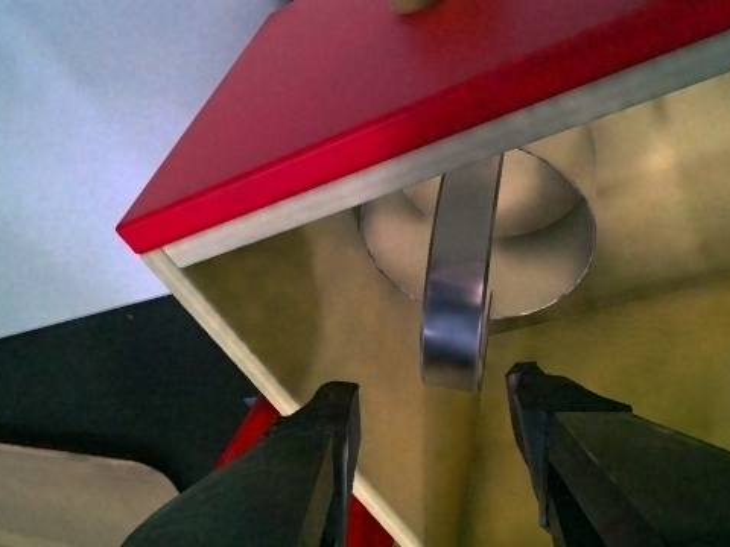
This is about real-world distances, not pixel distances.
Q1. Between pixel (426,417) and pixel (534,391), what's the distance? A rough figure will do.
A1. roughly 0.07 meters

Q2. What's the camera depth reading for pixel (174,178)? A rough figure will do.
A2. roughly 0.14 meters

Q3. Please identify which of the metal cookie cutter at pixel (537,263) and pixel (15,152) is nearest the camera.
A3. the metal cookie cutter at pixel (537,263)

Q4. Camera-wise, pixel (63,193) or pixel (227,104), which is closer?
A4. pixel (227,104)

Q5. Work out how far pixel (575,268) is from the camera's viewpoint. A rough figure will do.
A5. roughly 0.19 meters

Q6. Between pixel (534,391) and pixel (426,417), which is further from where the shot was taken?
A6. pixel (426,417)

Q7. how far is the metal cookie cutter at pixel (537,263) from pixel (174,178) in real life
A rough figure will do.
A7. roughly 0.11 meters

